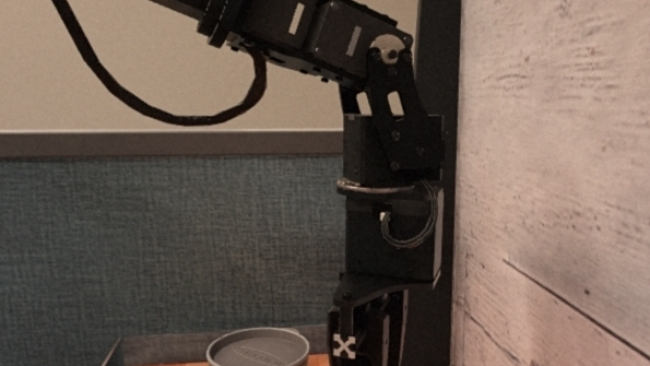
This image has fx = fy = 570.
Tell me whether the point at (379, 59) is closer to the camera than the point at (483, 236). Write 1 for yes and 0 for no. 1
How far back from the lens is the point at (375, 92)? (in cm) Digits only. 26.6
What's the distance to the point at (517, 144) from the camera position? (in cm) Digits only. 32.7
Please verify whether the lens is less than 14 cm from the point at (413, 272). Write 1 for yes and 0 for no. 0
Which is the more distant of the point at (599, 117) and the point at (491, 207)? point at (491, 207)
